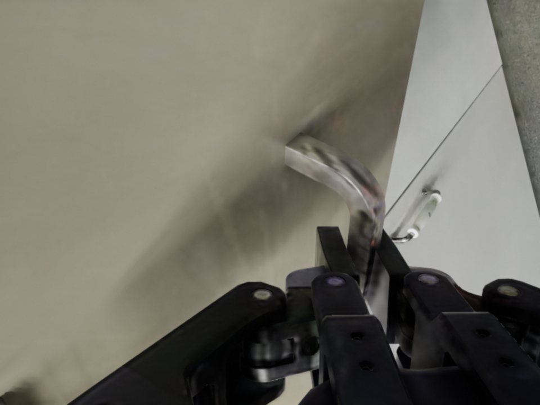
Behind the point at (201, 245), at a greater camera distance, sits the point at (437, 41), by 72.2 cm.
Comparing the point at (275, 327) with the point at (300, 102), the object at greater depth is the point at (300, 102).
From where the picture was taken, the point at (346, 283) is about 12.1 cm away.
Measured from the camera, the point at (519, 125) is 121.6 cm away.
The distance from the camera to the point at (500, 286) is 12.1 cm.
